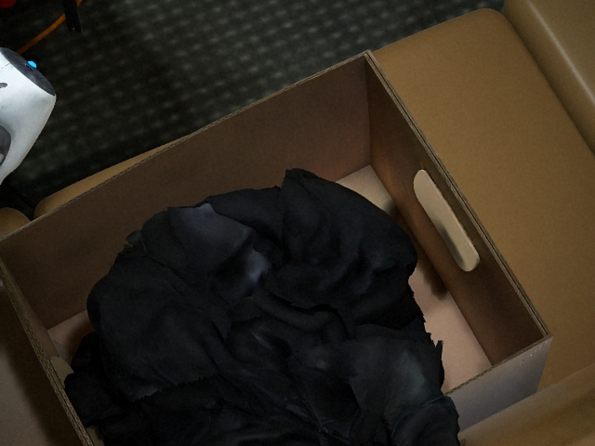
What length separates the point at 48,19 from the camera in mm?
2519

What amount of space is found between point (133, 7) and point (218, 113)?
240 mm

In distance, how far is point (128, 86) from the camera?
8.046 feet

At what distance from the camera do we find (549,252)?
5.836ft

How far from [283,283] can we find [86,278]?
29.2 cm

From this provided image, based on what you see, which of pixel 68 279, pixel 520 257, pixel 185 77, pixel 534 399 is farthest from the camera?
pixel 185 77

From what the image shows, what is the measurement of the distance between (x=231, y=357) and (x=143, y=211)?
26.7 cm

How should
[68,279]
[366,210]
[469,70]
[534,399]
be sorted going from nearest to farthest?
[534,399], [366,210], [68,279], [469,70]

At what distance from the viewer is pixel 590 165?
183.9cm

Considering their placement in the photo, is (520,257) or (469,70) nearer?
(520,257)

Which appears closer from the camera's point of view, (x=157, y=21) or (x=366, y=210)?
(x=366, y=210)

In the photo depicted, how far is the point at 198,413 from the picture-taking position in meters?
1.363

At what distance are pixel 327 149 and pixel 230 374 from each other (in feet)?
1.221

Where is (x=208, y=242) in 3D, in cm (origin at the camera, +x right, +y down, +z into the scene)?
(-7.5, 1.7, 140.7)

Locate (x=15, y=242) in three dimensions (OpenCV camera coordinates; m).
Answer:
(-0.251, 0.018, 1.477)

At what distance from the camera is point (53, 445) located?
1649 millimetres

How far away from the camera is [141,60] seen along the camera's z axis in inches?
97.53

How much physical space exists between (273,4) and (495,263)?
117.0 cm

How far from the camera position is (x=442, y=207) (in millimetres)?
1502

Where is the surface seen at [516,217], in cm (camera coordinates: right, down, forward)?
(23.7, -0.6, 179.6)

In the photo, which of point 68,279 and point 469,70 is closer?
point 68,279

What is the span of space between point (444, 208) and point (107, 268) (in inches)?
13.95

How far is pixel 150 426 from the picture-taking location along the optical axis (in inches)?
55.28
